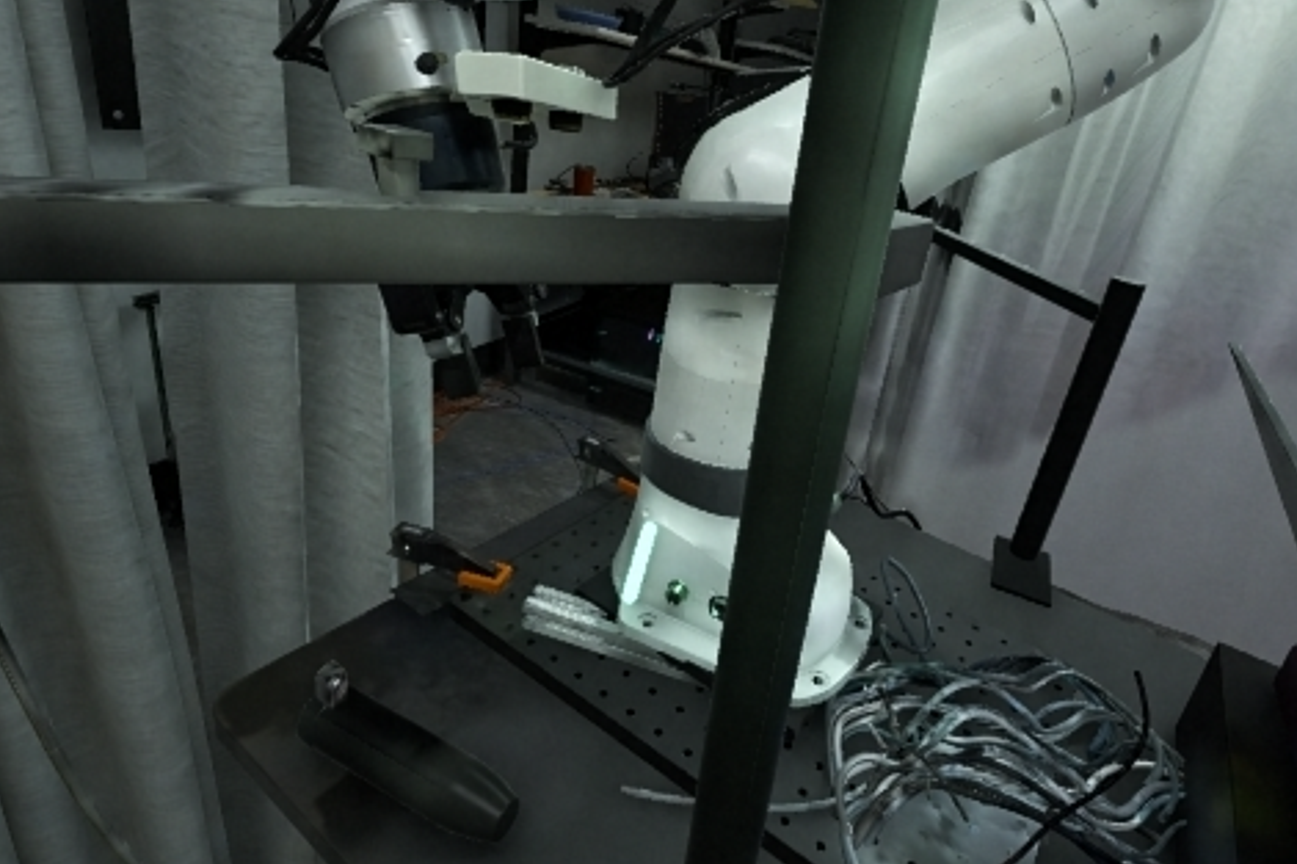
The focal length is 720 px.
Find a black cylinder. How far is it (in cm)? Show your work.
Position in the image: (332, 721)
Endpoints: (312, 698), (509, 830)
Span in pixels = √((509 − 312)² + (830 − 698)²) = 237 px
True span ≈ 15.2 cm
Depth = focal length × true span / span in pixels = 720 × 15.2 / 237 = 46.2 cm
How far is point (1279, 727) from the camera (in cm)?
49.0
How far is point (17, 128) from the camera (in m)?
0.449
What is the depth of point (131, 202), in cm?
16.4
